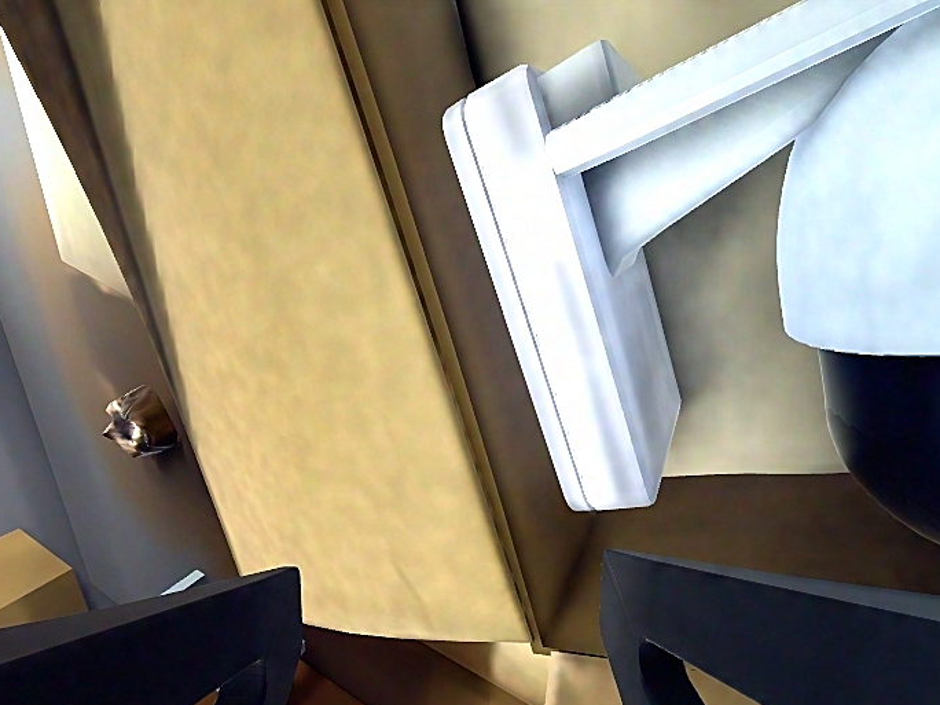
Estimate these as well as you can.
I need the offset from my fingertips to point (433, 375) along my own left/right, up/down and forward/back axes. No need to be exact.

1 centimetre left, 3 centimetres up and 10 centimetres forward in the hand's frame.

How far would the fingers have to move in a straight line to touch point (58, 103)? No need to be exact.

Estimated at 32 centimetres.

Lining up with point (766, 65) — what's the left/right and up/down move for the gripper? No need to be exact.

You'd go 7 centimetres right and 10 centimetres up.

